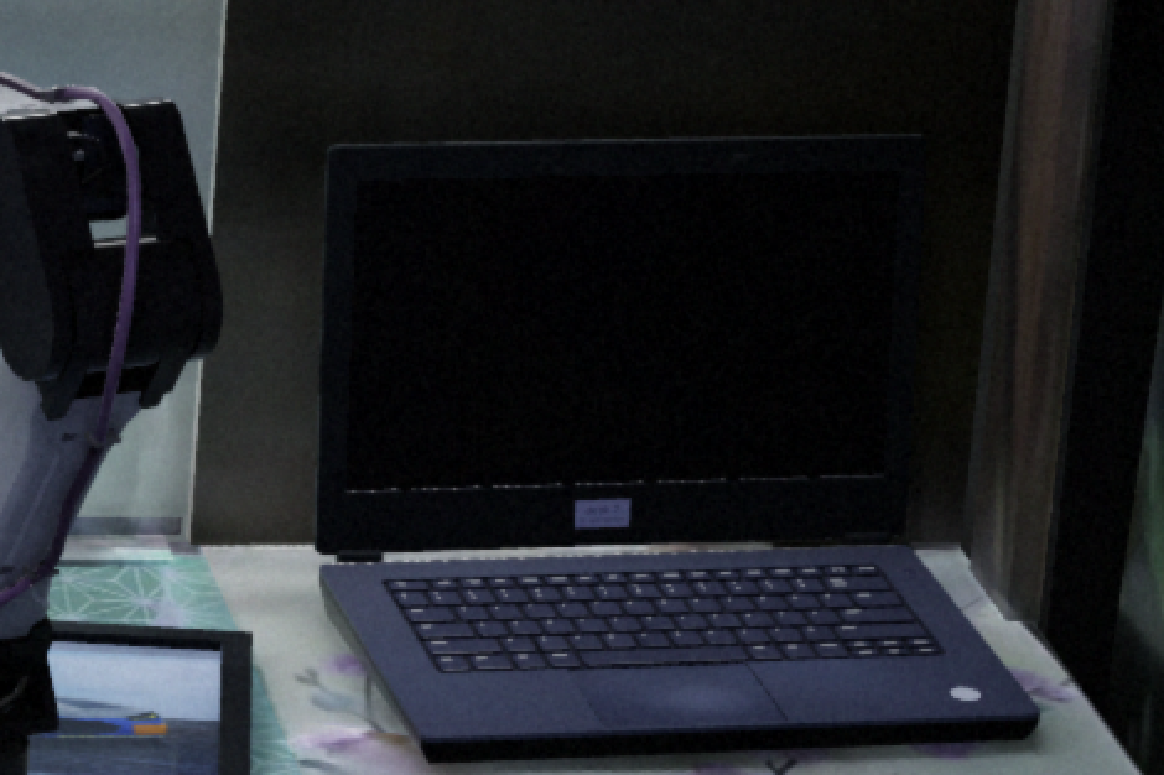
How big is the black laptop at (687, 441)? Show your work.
Real span ≈ 34.4 cm
Edges: (317, 456), (910, 433)
Apparent span = √((910 - 317)² + (456 - 433)²) = 593 px
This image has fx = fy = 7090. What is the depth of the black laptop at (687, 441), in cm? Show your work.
Distance = focal length · real span / apparent span = 7090 · 34.4 / 593 = 411.3 cm
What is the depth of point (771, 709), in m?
3.78
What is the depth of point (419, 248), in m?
3.88
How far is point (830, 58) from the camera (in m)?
3.96
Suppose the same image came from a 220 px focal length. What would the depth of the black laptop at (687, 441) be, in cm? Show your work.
Distance = focal length · real span / apparent span = 220 · 34.4 / 593 = 12.8 cm
